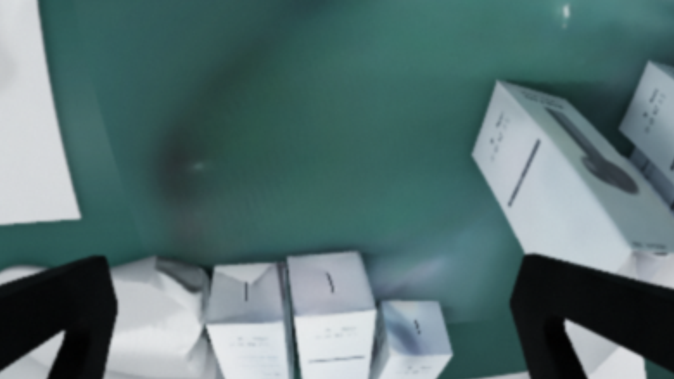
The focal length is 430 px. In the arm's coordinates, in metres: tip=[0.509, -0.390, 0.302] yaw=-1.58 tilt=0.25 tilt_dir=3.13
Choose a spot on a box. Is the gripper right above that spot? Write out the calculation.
Box: at (348, 314)
Going straight down, the gripper lands at: (297, 9)
Gap right in the picture ≈ 0.045 m
Gap up in the picture ≈ -0.223 m
Picture right, in the arm's axes = (cos(yaw), sin(yaw)) = (cos(-1.58), sin(-1.58)) = (-0.009, -1.000)
Picture up, in the arm's axes = (-sin(yaw), cos(yaw)) = (1.000, -0.009)
Move = gap right × picture right + gap up × picture up = 0.045 × (-0.009, -1.000) + (-0.223) × (1.000, -0.009) = (-0.223, -0.043) m
Goal = tip + move = (0.509, -0.390) + (-0.223, -0.043) = (0.286, -0.433) m
Length of the move = √((-0.223)² + (-0.043)²) = 0.227 m
Lined up (within 0.02 m)? 0.227 ≥ 0.02, so no
